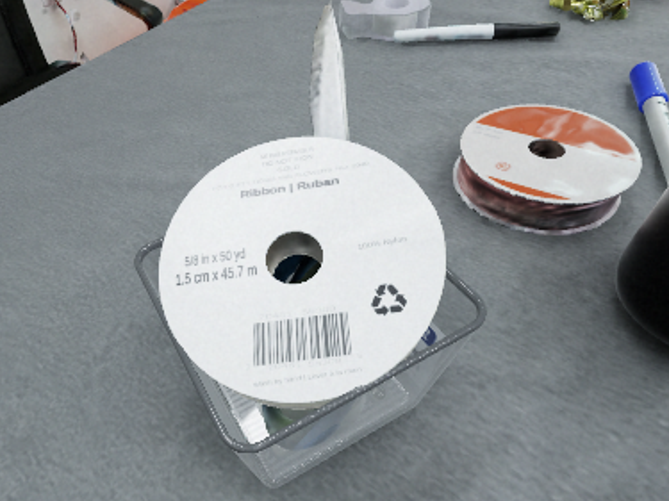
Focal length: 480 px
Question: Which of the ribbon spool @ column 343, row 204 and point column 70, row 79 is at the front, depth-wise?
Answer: The ribbon spool @ column 343, row 204

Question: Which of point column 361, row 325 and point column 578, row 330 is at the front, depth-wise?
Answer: Point column 361, row 325

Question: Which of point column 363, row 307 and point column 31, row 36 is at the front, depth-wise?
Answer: Point column 363, row 307

